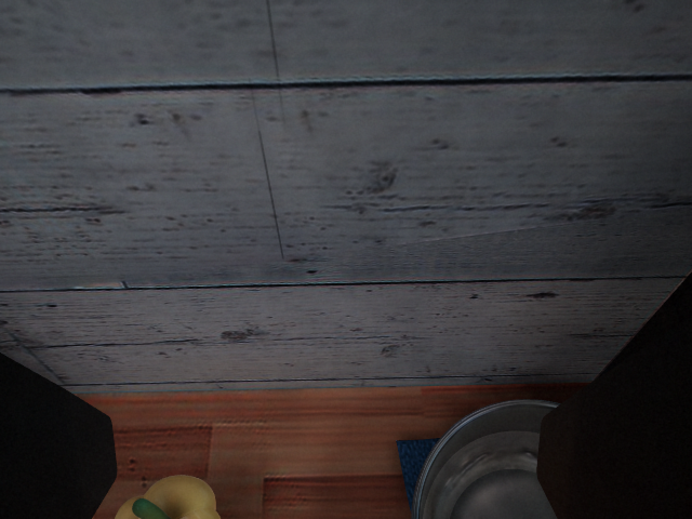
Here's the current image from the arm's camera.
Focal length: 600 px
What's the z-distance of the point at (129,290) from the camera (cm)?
about 25.3cm
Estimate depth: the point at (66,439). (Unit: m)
about 0.086m
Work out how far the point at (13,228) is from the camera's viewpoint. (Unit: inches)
about 8.4in
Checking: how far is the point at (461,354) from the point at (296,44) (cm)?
about 20.7cm
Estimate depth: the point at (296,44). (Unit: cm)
about 15.1cm
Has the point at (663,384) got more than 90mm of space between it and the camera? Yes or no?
no
